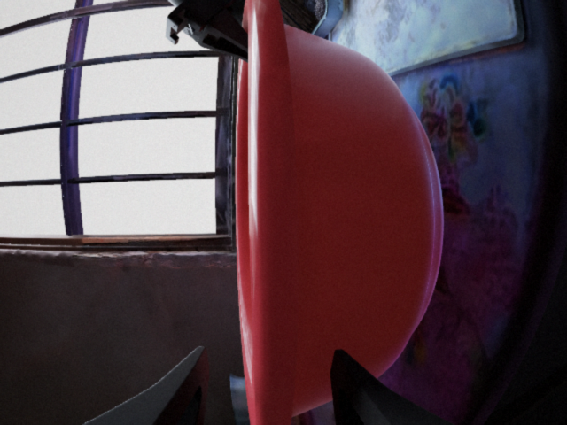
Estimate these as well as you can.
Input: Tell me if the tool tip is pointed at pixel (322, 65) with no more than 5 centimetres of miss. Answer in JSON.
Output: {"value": false}
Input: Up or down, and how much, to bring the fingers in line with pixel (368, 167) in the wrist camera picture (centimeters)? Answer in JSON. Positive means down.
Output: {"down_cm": -6.7}
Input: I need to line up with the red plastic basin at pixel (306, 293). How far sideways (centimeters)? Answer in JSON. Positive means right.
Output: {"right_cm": 1.3}
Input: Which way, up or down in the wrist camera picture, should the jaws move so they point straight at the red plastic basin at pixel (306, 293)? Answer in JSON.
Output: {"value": "up"}
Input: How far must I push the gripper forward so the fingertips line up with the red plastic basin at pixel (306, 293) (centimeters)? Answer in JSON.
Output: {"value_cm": 0.7}
